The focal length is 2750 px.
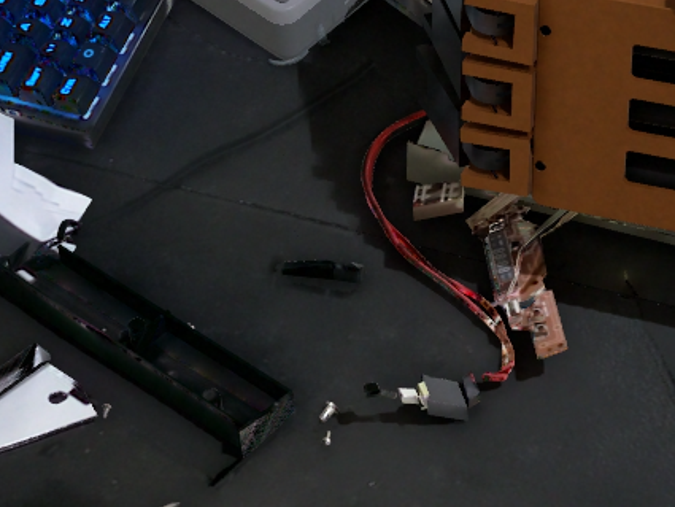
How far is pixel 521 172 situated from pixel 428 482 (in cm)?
15.4

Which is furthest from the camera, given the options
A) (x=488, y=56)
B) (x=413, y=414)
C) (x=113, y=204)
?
(x=113, y=204)

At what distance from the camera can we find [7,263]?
1.395 m

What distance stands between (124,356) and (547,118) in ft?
0.796

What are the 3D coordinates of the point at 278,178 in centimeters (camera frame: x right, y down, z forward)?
(-3.0, -3.9, 142.2)

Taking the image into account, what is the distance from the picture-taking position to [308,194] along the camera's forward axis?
1413mm

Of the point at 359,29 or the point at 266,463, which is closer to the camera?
the point at 266,463

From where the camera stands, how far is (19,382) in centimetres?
135.0

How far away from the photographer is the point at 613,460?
50.99 inches

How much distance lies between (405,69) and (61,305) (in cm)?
24.1

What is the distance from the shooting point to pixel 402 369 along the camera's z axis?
1338 millimetres

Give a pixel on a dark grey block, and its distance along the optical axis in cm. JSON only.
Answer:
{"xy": [442, 398], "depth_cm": 130.0}

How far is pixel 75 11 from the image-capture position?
4.830ft

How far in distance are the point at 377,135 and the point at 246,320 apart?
0.135m

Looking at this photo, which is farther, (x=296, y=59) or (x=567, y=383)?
(x=296, y=59)

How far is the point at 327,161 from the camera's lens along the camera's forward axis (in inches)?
56.18

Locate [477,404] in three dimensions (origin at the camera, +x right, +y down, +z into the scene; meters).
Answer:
(0.067, 0.072, 1.321)

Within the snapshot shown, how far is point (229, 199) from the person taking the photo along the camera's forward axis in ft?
4.644
